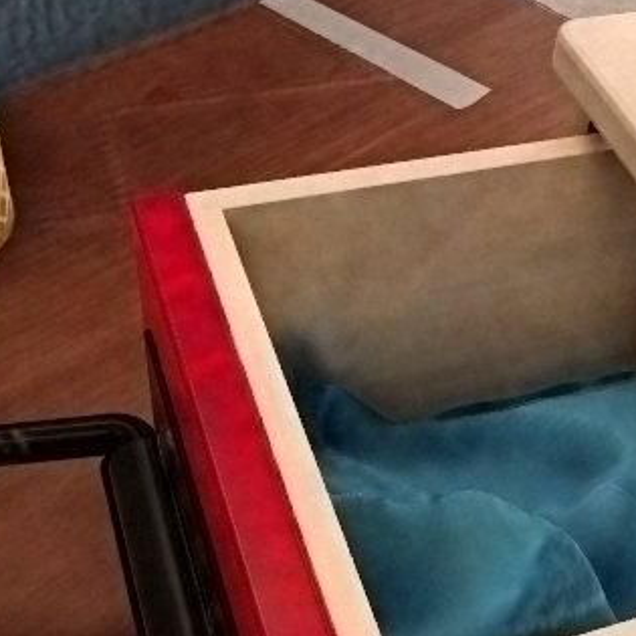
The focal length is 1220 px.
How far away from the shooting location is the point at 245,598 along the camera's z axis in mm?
167

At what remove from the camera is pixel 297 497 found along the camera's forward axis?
0.578ft

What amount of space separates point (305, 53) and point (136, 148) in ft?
0.25

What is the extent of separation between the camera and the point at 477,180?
236 millimetres

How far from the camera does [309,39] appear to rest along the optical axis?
0.43 meters

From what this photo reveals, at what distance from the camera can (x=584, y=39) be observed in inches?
9.45

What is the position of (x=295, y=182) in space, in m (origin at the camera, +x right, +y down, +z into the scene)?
(-0.004, -0.025, 0.229)

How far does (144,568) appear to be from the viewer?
212mm

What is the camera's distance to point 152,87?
0.40 meters

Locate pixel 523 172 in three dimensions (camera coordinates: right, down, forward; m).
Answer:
(0.041, -0.029, 0.238)

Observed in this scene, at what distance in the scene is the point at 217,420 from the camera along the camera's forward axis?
0.19 metres

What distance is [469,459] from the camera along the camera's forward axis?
249 mm

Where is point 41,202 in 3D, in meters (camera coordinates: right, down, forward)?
(-0.077, -0.032, 0.359)
